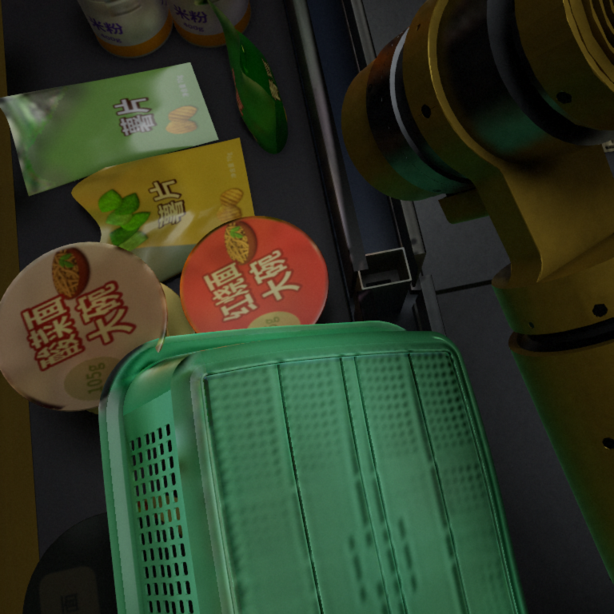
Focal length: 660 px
sensor-to-pixel (151, 324) distance: 54.3 centimeters
sensor-to-dark green snack bag at pixel (255, 85) distance: 70.9 centimeters
sensor-to-light green snack bag at pixel (83, 128) distance: 78.8 centimeters
sensor-to-pixel (127, 591) distance: 47.1 centimeters
sensor-to-green plastic basket at pixel (391, 498) distance: 47.0 centimeters
